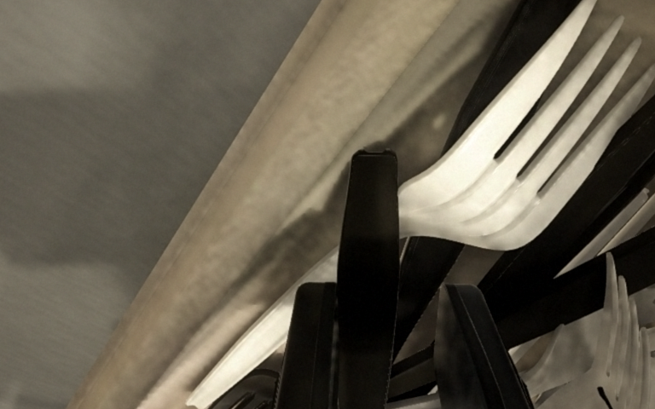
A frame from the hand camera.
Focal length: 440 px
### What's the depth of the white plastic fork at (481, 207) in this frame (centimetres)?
Looks like 7.2 centimetres.

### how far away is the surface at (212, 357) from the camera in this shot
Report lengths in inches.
Estimated at 5.2 inches.

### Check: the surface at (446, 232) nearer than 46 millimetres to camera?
no

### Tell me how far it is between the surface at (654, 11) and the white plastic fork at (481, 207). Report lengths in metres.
Just about 0.038 metres.

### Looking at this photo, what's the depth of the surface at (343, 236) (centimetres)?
It's roughly 8.3 centimetres from the lens.

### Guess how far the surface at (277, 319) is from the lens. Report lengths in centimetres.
I'd estimate 11.8 centimetres.

